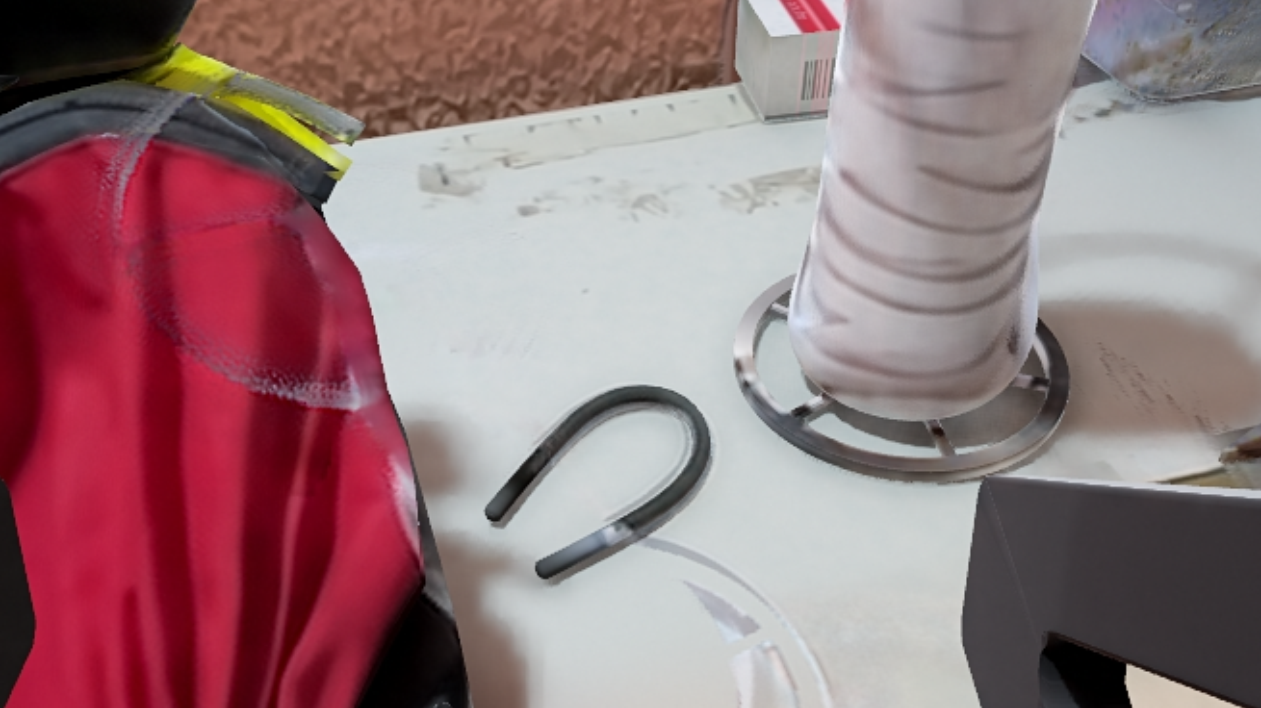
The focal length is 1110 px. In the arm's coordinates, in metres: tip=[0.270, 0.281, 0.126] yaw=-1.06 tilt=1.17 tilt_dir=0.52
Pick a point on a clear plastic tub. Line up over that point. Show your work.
Clear plastic tub: at (1134, 39)
Where the gripper would land: below the picture
Gap right in the picture ≈ 0.191 m
Gap up in the picture ≈ 0.315 m
Picture right, in the arm's axes = (cos(yaw), sin(yaw)) = (cos(-1.06), sin(-1.06)) = (0.489, -0.872)
Picture up, in the arm's axes = (-sin(yaw), cos(yaw)) = (0.872, 0.489)
Move = gap right · picture right + gap up · picture up = 0.191 · (0.489, -0.872) + 0.315 · (0.872, 0.489) = (0.368, -0.013) m
Goal = tip + move = (0.270, 0.281) + (0.368, -0.013) = (0.638, 0.268) m
Length of the move = √(0.368² + (-0.013)²) = 0.368 m
Lined up before the move (within 0.02 m)? 0.368 ≥ 0.02, so no
